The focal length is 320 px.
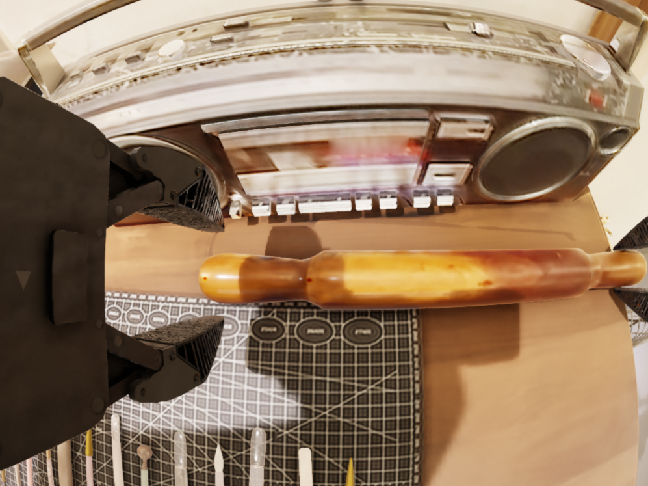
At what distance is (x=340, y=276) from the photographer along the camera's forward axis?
0.682 ft

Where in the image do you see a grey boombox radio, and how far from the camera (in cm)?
[294,98], 16.1 cm

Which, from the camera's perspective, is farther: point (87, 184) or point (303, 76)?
point (303, 76)

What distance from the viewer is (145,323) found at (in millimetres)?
239

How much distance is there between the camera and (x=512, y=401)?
0.20 metres

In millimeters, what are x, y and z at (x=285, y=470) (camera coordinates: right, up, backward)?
(-28, -162, -192)

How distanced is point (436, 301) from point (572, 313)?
0.15m

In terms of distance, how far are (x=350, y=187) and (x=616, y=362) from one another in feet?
0.97

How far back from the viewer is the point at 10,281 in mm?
43

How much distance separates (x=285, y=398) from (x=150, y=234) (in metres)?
0.19

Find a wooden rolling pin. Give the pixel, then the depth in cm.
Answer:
(541, 266), 20.1 cm

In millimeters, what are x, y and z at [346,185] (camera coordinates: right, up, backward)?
(16, 42, -233)

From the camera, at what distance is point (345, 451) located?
0.20 meters

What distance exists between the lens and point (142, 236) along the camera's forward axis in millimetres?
275

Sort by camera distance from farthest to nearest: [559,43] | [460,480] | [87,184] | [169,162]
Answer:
[460,480]
[559,43]
[169,162]
[87,184]

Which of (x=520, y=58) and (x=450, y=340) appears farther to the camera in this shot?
(x=450, y=340)

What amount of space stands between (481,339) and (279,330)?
15.6 cm

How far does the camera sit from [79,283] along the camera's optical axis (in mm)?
61

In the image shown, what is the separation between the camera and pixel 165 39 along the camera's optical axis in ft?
0.54
